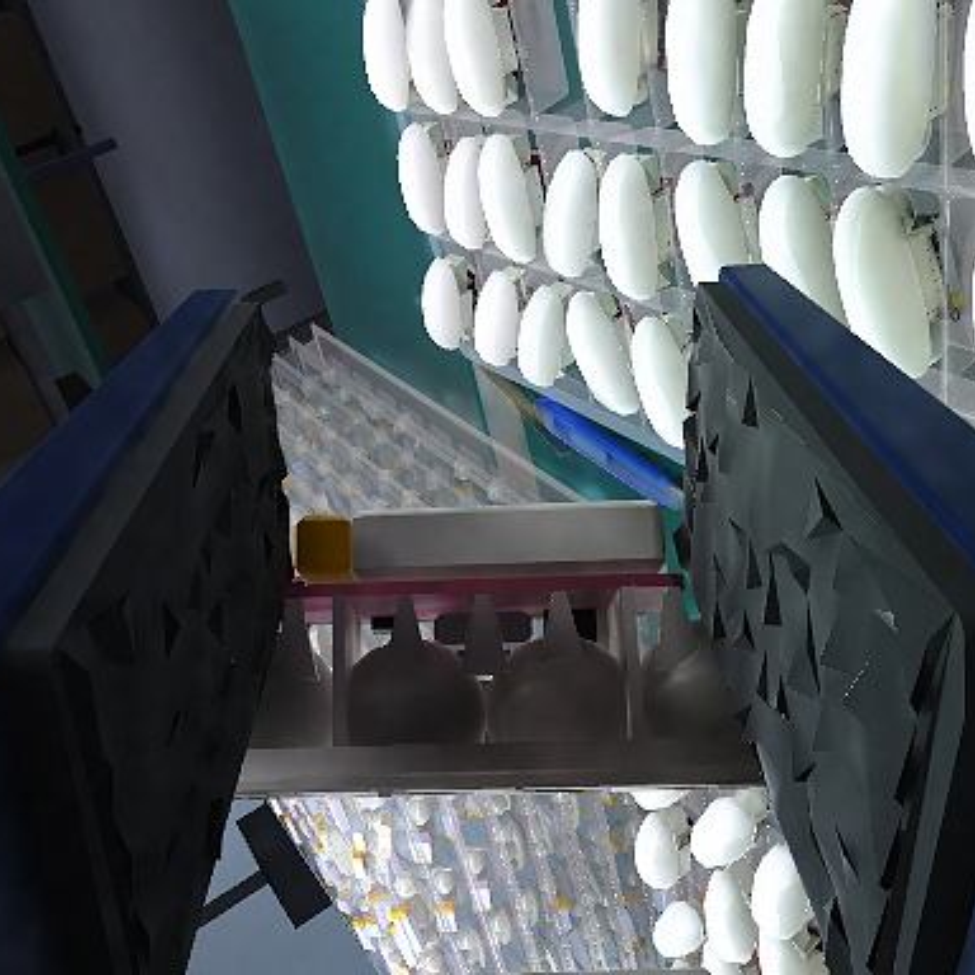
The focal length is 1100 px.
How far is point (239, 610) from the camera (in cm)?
7.4
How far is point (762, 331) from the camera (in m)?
0.073
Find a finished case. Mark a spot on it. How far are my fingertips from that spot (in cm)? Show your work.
Where the fingertips would meet: pixel (481, 436), depth ≈ 9.2 cm
Finished case: pixel (900, 67), depth ≈ 29.5 cm
Forward = object depth - fingertip depth = 29.5 - 9.2 = 20.3 cm
Right of the fingertips ≈ 12.5 cm
Down from the fingertips ≈ -10.9 cm
Distance = sqrt(forward^2 + right^2 + down^2) = sqrt(20.3^2 + 12.5^2 + (-10.9)^2) = 26.2 cm
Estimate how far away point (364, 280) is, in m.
0.813
